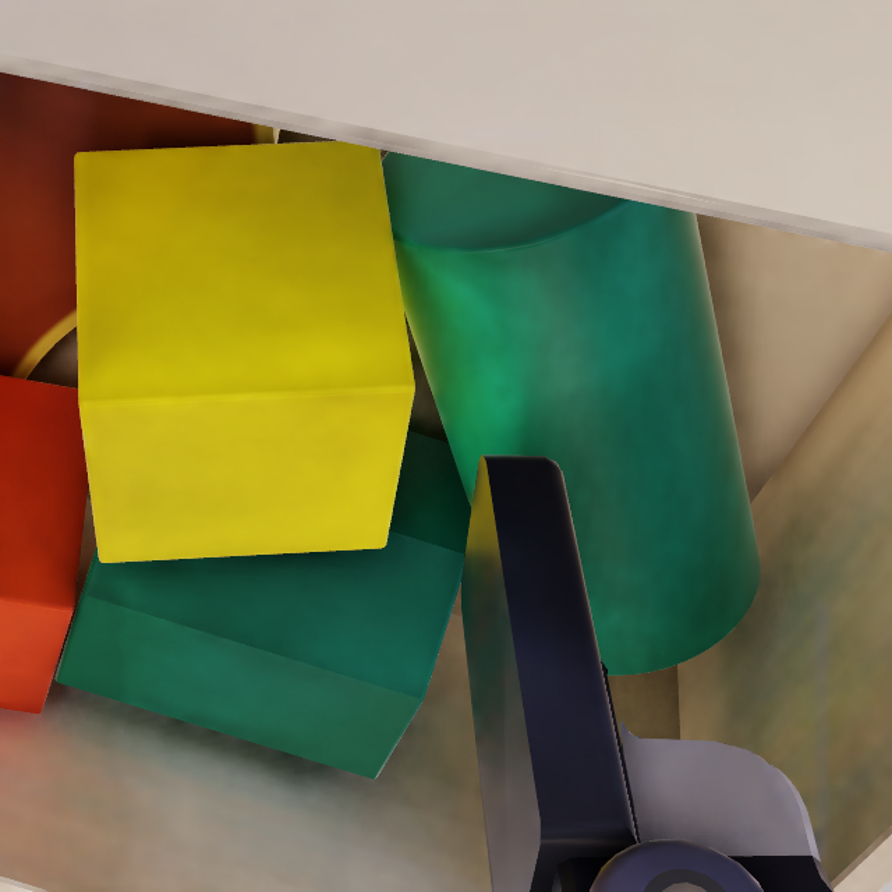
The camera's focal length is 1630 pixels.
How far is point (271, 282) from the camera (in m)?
0.145
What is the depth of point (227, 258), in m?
0.147
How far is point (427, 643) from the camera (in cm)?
17.2
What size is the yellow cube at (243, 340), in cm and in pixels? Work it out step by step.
True span ≈ 4.0 cm
Edges: (233, 145), (255, 554)
Apparent span = √((255 - 233)² + (554 - 145)²) = 410 px
